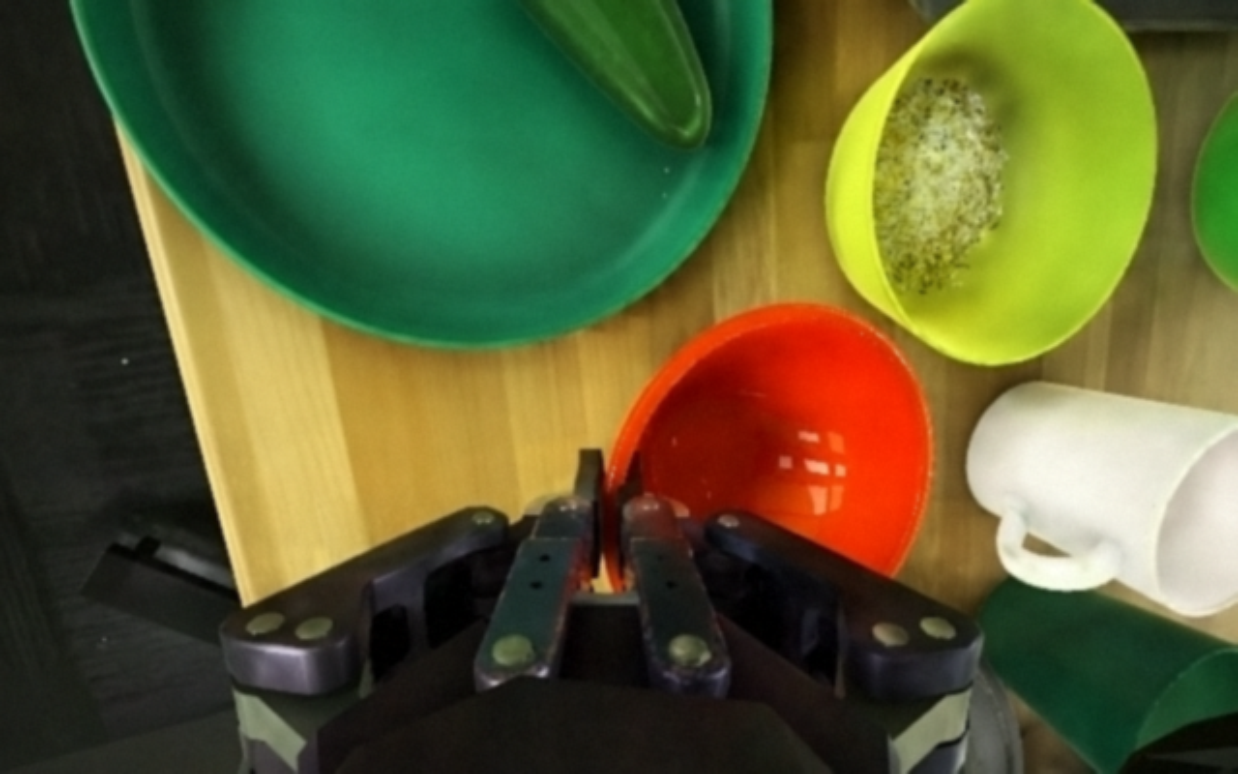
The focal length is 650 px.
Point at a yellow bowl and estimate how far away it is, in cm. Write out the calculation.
Pixel: (1051, 99)
Opposite edges: (876, 307), (1135, 48)
Size in pixels = √((1135 − 876)² + (307 − 48)²) = 366 px
Physical size ≈ 12.3 cm
Depth = focal length × physical size / size in pixels = 650 × 12.3 / 366 = 21.8 cm
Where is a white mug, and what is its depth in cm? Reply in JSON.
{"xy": [1105, 455], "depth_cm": 23.6}
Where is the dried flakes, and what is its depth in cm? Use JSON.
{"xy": [921, 235], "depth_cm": 25.6}
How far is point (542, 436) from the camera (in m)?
0.233
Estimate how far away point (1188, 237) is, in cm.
30.7
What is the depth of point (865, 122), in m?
0.205
